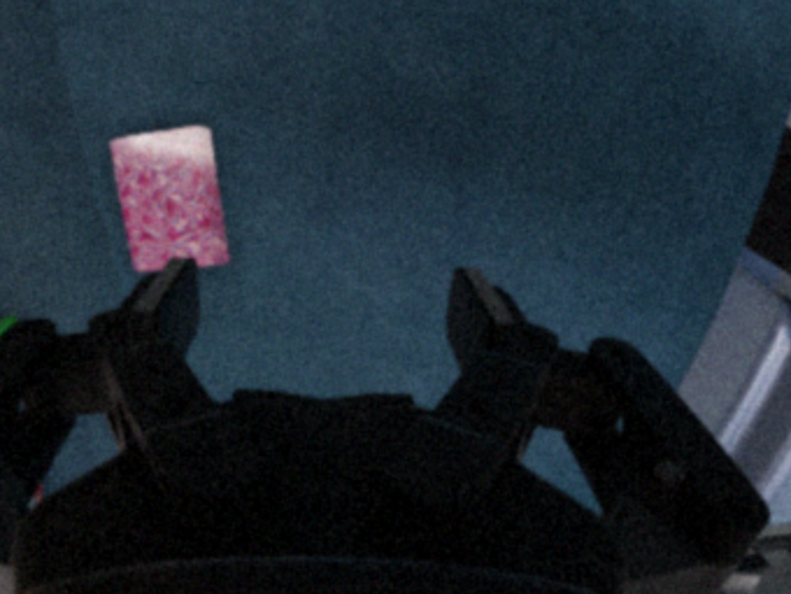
Prompt: What's the left-right and up-down distance between where the gripper is pointing and the point at (x=601, y=292), in inches?
Response: 7.5 inches to the right, 3.1 inches down

Prompt: Would the gripper still be short of the pink patterned rectangle seen at (x=145, y=189) after advancing 3.2 inches in the direction it points? Write 1 for yes and 0 for no.
Response: 1

Prompt: tcp to the point at (x=601, y=292) along the approach axis, how far
In inches, please.
Response: 6.8 inches

Prompt: how far left or right do the fingers have to go to be in line with the pink patterned rectangle seen at (x=145, y=189)
In inches, please.
Response: 4.3 inches to the left

